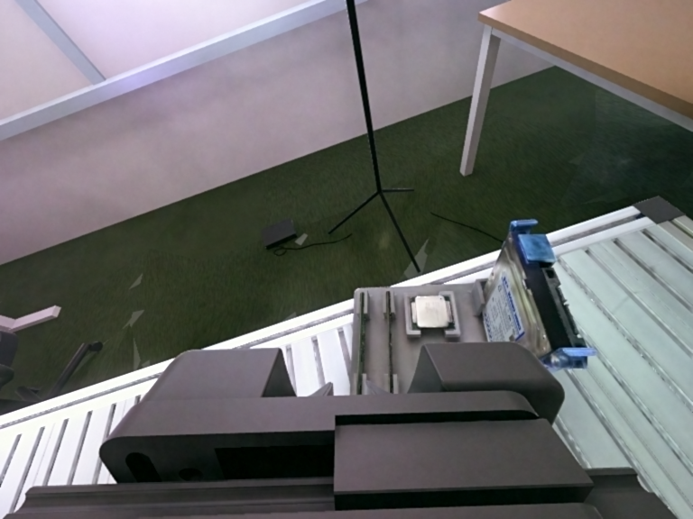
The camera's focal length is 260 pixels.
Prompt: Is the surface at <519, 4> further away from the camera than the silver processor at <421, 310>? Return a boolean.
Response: true

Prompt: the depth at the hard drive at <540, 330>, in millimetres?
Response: 189

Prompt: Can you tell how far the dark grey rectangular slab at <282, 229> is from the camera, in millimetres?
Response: 1643

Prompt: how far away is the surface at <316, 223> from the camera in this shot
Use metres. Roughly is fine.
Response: 1.67

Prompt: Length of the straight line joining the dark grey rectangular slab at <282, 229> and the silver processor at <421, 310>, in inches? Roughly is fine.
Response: 56

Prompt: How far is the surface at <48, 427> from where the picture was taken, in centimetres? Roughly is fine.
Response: 40

